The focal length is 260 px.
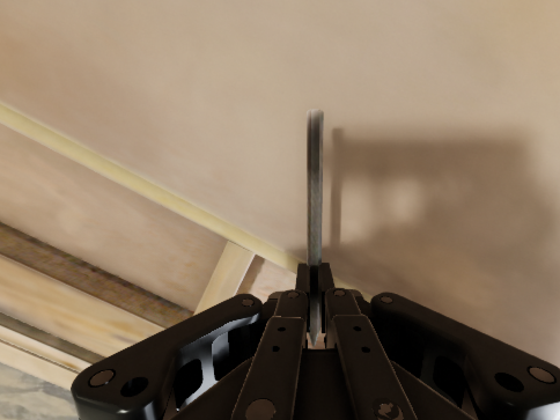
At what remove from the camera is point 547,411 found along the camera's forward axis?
50 millimetres

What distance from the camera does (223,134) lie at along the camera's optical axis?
7.40 inches

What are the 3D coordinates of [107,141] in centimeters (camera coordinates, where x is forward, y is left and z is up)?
(19.9, 11.5, 4.4)

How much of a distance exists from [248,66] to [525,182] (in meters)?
0.206

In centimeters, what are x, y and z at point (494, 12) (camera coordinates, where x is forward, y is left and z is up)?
(15.5, -13.3, 12.0)

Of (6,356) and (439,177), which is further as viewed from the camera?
(6,356)

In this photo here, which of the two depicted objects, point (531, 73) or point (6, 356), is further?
point (6, 356)

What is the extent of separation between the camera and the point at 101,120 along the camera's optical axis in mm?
197

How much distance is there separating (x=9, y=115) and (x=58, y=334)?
175mm

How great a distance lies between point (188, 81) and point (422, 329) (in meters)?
0.193

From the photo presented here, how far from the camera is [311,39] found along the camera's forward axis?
17.2 cm

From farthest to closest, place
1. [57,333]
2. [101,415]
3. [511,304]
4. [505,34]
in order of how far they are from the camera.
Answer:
[57,333]
[511,304]
[505,34]
[101,415]

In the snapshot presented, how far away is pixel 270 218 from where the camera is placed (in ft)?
0.635

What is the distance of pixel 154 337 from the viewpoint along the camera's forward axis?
83mm

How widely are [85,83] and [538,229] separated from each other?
331 millimetres

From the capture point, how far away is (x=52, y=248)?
10.32 inches

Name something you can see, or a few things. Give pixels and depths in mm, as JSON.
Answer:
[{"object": "dark pencil", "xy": [317, 155], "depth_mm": 132}]

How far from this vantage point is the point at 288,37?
0.173m
